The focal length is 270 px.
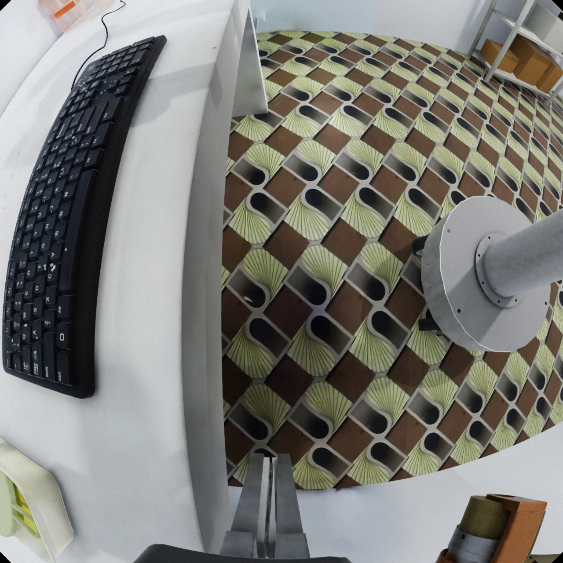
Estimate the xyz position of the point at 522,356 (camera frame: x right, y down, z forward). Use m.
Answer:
(1.187, 0.367, 0.911)

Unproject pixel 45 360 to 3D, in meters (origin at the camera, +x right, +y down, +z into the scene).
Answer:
(-0.192, 0.064, 0.153)

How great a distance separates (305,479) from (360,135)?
1.62 metres

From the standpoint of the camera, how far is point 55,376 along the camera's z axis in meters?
0.15

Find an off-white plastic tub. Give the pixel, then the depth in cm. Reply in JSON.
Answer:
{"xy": [49, 479], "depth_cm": 14.2}

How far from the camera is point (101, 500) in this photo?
0.481 feet

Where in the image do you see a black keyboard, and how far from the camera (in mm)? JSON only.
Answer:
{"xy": [43, 296], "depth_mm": 170}

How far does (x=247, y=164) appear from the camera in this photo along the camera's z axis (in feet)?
3.92

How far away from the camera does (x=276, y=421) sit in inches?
38.14

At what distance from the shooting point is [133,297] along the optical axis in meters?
0.18

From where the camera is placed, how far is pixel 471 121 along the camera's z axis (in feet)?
3.85

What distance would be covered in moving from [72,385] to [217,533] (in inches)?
7.36

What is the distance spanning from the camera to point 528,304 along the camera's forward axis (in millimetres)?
642

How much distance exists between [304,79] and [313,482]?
2.09m

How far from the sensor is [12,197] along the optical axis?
0.22 m

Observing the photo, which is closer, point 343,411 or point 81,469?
point 81,469

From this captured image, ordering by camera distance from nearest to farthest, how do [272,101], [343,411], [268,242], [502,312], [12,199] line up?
[12,199], [502,312], [343,411], [268,242], [272,101]

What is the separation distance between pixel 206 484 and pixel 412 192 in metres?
1.29
